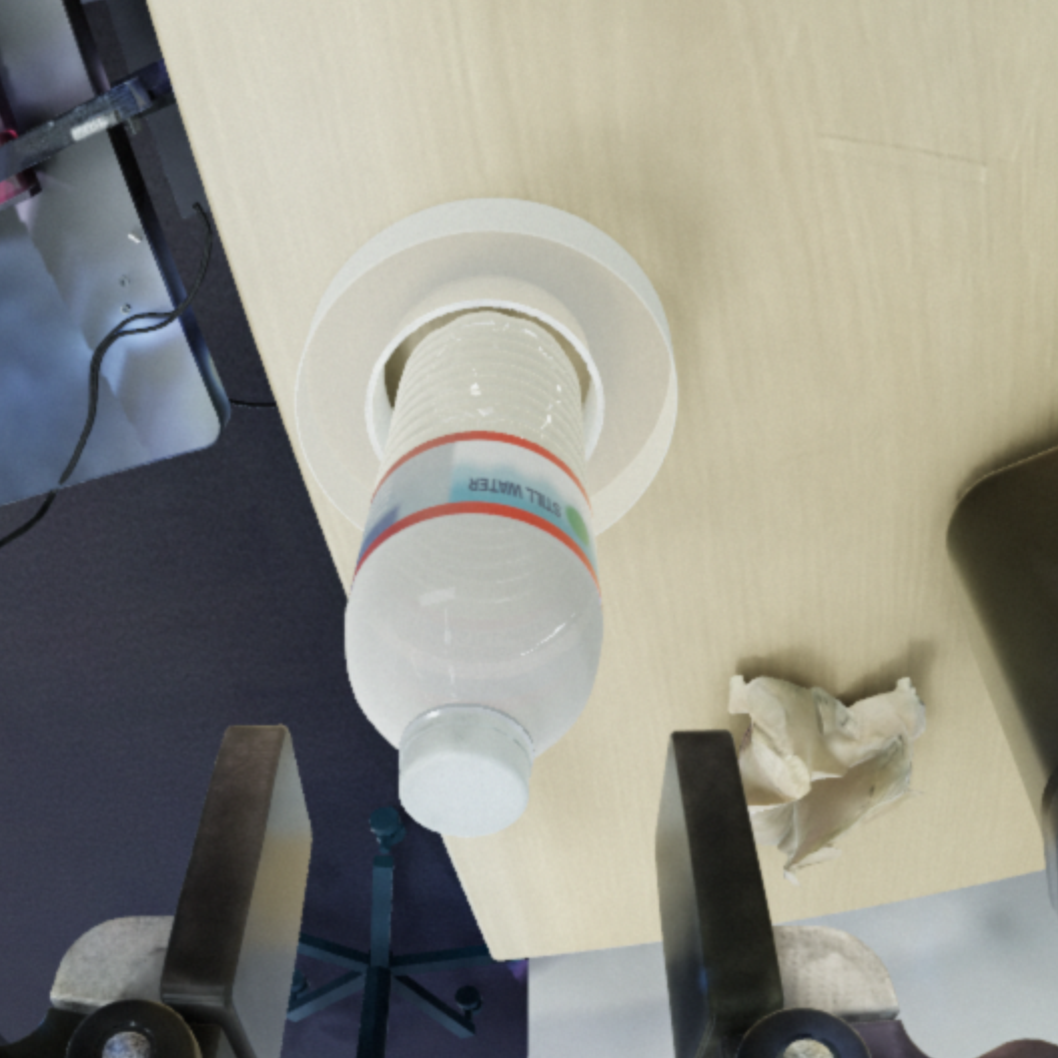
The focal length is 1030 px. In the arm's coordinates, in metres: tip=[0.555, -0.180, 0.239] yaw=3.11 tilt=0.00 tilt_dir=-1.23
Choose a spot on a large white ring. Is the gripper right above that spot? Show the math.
Large white ring: at (475, 233)
Spot straight below the gripper: (509, 207)
Offset right in the picture ≈ -0.010 m
Offset up in the picture ≈ -0.002 m
Picture right, in the arm's axes = (cos(yaw), sin(yaw)) = (cos(3.11), sin(3.11)) = (-1.000, 0.032)
Picture up, in the arm's axes = (-sin(yaw), cos(yaw)) = (-0.032, -1.000)
Move = offset right * picture right + offset up * picture up = -0.010 * (-1.000, 0.032) + (-0.002) * (-0.032, -1.000) = (0.010, 0.002) m
Target = tip + move = (0.555, -0.180) + (0.010, 0.002) = (0.565, -0.178) m
Length of the move = sqrt(0.010^2 + 0.002^2) = 0.010 m
Lined up (within 0.02 m)? 0.010 < 0.02, so yes
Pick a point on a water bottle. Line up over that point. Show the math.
Water bottle: at (463, 604)
Spot straight below the gripper: (509, 207)
Offset right in the picture ≈ -0.008 m
Offset up in the picture ≈ -0.043 m
Picture right, in the arm's axes = (cos(yaw), sin(yaw)) = (cos(3.11), sin(3.11)) = (-1.000, 0.032)
Picture up, in the arm's axes = (-sin(yaw), cos(yaw)) = (-0.032, -1.000)
Move = offset right * picture right + offset up * picture up = -0.008 * (-1.000, 0.032) + (-0.043) * (-0.032, -1.000) = (0.009, 0.043) m
Target = tip + move = (0.555, -0.180) + (0.009, 0.043) = (0.564, -0.137) m
Length of the move = sqrt(0.009^2 + 0.043^2) = 0.044 m
Already lined up (within 0.02 m)? 0.044 >= 0.02, so no
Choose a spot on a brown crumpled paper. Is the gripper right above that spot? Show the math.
Brown crumpled paper: at (790, 762)
Spot straight below the gripper: (509, 207)
Offset right in the picture ≈ 0.114 m
Offset up in the picture ≈ -0.213 m
Picture right, in the arm's axes = (cos(yaw), sin(yaw)) = (cos(3.11), sin(3.11)) = (-1.000, 0.032)
Picture up, in the arm's axes = (-sin(yaw), cos(yaw)) = (-0.032, -1.000)
Move = offset right * picture right + offset up * picture up = 0.114 * (-1.000, 0.032) + (-0.213) * (-0.032, -1.000) = (-0.107, 0.217) m
Target = tip + move = (0.555, -0.180) + (-0.107, 0.217) = (0.448, 0.037) m
Length of the move = sqrt((-0.107)^2 + 0.217^2) = 0.242 m
Lined up (within 0.02 m)? 0.242 >= 0.02, so no
